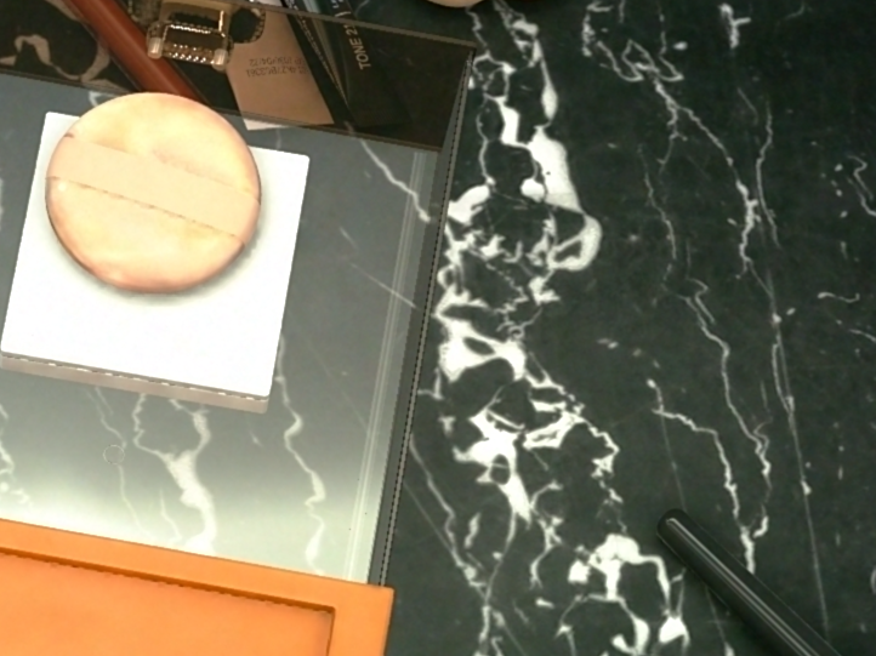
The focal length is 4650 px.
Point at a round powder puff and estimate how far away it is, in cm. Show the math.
Pixel: (132, 220)
Edge pixels: (45, 193), (260, 193)
Size in the image = 260 - 45 = 215 px
Physical size ~ 6.0 cm
Depth = focal length * physical size / size in the image = 4650 * 6.0 / 215 = 129.8 cm
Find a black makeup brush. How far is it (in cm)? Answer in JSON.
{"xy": [739, 595], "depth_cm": 144.7}
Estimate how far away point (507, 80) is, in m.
1.53
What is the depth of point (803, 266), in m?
1.51
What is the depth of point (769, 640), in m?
1.44
